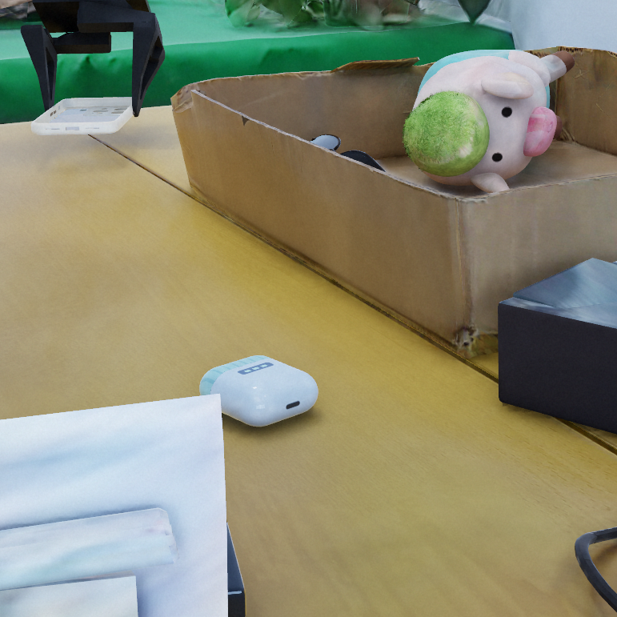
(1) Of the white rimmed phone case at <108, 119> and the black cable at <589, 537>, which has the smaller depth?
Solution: the black cable
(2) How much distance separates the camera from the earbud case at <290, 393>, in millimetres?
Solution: 625 mm
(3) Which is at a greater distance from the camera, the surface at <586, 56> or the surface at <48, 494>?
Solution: the surface at <586, 56>
